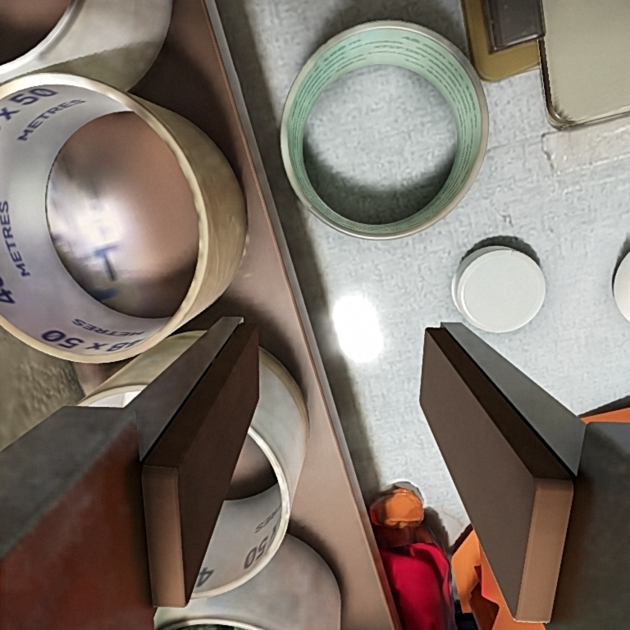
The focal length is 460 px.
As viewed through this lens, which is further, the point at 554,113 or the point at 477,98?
the point at 554,113

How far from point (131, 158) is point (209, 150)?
0.130 ft

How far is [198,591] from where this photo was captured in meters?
0.158

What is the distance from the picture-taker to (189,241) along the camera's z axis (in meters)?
0.177

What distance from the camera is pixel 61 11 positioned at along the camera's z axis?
0.524 feet

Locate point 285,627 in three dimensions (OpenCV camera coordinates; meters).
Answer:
(-0.011, 0.112, 0.166)

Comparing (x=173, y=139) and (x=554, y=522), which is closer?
(x=554, y=522)

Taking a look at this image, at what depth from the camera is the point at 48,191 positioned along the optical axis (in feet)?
0.580

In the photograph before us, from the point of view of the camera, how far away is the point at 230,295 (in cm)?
18.1

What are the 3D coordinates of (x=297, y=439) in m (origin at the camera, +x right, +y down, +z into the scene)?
(-0.006, 0.045, 0.165)

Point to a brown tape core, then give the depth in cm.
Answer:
(48, 326), 15.4 cm

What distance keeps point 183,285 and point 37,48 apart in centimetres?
8.7

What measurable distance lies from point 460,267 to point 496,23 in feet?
0.359

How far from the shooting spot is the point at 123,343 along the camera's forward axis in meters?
0.153

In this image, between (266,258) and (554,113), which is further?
(554,113)

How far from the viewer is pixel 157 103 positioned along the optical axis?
0.165 meters

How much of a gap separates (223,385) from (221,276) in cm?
10.2

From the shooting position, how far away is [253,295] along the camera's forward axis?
0.180 m
